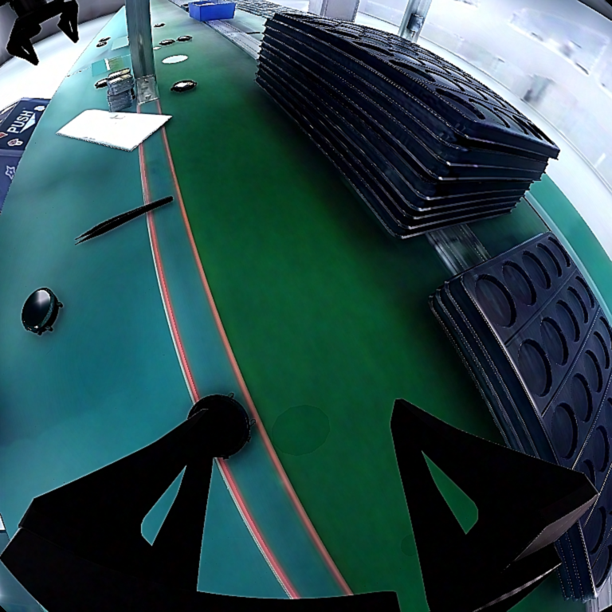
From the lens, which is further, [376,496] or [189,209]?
[189,209]

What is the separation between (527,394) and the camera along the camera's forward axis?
0.573ft

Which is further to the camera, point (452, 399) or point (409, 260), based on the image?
point (409, 260)

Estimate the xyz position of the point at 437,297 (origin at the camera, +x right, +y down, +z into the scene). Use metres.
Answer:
(0.111, -0.007, 0.234)

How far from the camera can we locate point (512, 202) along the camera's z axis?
1.137 ft

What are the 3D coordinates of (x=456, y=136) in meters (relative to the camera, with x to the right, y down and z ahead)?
(0.118, -0.133, 0.185)

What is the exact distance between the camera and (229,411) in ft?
0.616

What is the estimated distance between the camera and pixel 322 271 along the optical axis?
0.271 metres

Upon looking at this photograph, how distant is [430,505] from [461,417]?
0.182 metres

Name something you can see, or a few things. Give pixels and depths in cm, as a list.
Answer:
- white sheet [132,131]: 33.4 cm
- blue parts bin [202,11]: 71.1 cm
- black tweezers [129,214]: 25.8 cm
- black tray [474,128]: 17.6 cm
- metal post [138,28]: 27.5 cm

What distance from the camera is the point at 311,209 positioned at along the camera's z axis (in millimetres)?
306

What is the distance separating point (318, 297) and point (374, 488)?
16.7 centimetres

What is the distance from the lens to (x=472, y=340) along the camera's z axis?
0.213 m

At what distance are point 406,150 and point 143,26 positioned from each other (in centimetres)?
48.9

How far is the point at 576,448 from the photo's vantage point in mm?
160

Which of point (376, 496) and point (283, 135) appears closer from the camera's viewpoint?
point (376, 496)

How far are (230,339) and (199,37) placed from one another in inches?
41.00

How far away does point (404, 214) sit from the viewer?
25.4 cm
